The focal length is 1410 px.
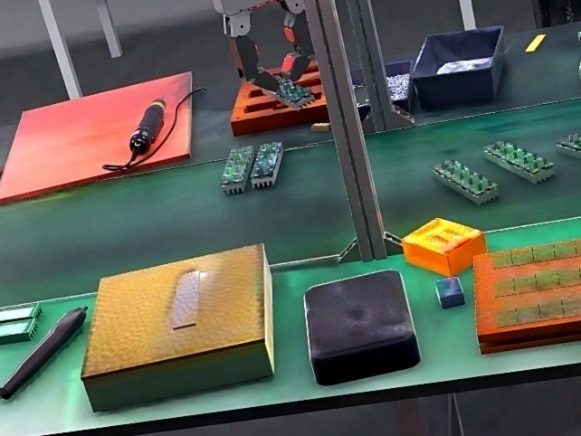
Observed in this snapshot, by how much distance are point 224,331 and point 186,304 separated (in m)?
0.12

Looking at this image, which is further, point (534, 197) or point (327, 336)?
point (534, 197)

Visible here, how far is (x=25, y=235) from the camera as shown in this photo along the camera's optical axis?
2.66 m

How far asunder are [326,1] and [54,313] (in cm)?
70.9

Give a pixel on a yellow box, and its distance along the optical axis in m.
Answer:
(172,355), 1.979 m

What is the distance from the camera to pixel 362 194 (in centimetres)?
218.8

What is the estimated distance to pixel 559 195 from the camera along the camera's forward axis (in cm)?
229.7

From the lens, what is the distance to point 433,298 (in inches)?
82.29

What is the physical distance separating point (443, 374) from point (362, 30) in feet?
2.98

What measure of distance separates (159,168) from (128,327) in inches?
29.70

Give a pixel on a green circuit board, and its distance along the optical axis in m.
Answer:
(300,94), 2.706 m

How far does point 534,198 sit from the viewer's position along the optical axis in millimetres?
2309

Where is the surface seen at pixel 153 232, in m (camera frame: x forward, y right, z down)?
(2.537, -0.248, 0.025)

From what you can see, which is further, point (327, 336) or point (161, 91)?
point (161, 91)

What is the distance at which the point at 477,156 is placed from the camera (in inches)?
98.71

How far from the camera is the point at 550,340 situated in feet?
6.24

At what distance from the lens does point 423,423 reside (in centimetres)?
239.7

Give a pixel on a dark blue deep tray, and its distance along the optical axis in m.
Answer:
(446, 93), 2.726 m

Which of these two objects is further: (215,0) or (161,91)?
(161,91)

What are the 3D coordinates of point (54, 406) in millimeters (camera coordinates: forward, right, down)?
(2065, -346, 277)
